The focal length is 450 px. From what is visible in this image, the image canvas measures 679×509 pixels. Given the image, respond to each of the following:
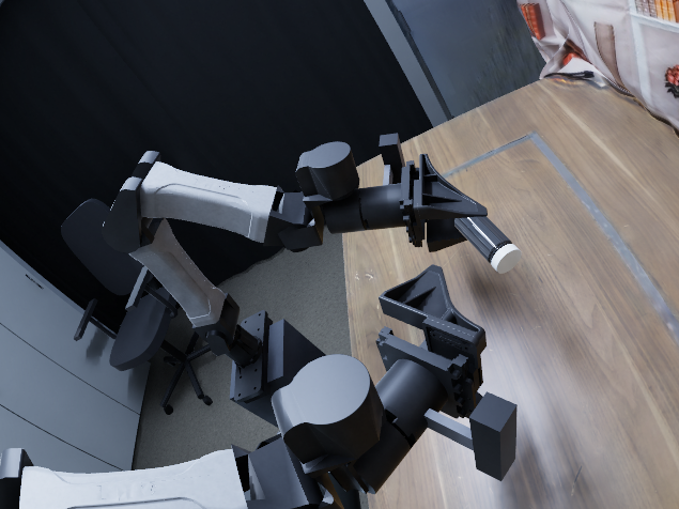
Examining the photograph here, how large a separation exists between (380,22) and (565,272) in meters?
1.72

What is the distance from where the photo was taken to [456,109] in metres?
2.28

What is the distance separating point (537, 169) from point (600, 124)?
176mm

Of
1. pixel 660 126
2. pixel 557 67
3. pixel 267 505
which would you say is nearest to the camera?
pixel 267 505

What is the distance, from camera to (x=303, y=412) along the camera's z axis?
273 millimetres

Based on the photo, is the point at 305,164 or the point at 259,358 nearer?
the point at 305,164

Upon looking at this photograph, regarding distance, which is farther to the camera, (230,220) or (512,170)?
(512,170)

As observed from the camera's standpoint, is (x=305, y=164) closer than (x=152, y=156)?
Yes

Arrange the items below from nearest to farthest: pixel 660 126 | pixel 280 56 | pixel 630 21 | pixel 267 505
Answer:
pixel 267 505, pixel 630 21, pixel 660 126, pixel 280 56

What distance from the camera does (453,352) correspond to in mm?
344

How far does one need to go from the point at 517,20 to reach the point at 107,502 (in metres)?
2.40

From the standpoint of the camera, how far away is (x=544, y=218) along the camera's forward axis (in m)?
0.69

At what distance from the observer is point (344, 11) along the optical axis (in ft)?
6.18

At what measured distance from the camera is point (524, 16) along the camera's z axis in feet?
3.29

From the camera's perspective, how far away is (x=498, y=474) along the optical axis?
0.31m

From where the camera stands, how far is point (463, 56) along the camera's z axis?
2.08m

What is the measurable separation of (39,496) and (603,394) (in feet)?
1.93

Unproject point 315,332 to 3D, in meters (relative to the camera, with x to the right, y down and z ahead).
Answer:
(-0.118, 0.375, 2.163)

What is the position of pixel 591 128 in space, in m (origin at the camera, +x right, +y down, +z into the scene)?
(0.490, -0.261, 0.765)

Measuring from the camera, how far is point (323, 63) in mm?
2056

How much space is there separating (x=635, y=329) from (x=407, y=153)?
702 millimetres

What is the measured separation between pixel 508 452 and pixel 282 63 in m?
2.09

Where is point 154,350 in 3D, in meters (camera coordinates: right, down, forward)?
(-0.926, 0.450, 2.062)
